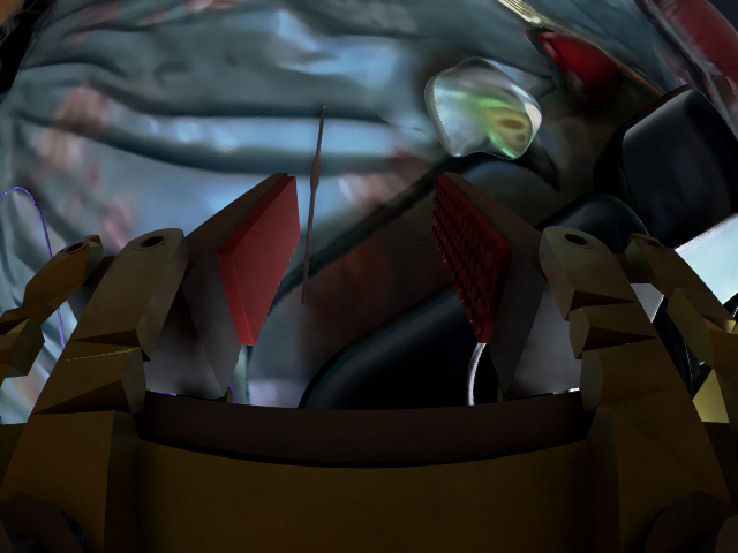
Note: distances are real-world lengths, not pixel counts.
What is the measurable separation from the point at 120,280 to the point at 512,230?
0.205 ft

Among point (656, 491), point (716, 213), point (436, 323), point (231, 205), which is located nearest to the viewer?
point (656, 491)

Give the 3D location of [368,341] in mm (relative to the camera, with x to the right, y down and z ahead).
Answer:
(0, 29, 141)

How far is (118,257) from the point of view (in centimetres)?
3.7

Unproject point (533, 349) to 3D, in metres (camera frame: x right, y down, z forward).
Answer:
(0.026, 0.011, 0.045)

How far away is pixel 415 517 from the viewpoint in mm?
16

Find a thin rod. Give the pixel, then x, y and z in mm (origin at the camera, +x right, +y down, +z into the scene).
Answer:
(305, 286), at (-37, 6, 184)

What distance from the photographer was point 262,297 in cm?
6.7

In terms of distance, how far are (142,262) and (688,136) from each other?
15.83 inches

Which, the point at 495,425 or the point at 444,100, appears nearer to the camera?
the point at 495,425

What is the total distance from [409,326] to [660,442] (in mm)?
133

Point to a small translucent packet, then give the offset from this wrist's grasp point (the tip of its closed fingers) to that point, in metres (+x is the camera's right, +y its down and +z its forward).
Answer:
(492, 103), offset (0.082, -0.089, 0.075)

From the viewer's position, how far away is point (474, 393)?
17.2 cm

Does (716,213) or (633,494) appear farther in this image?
(716,213)

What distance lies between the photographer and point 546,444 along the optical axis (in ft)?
0.069

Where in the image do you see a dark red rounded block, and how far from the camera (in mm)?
[588, 73], 194 mm

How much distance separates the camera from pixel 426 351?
171 millimetres

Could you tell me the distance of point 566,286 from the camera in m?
0.032

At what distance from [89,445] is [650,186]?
1.000 ft

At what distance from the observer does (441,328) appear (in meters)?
0.166
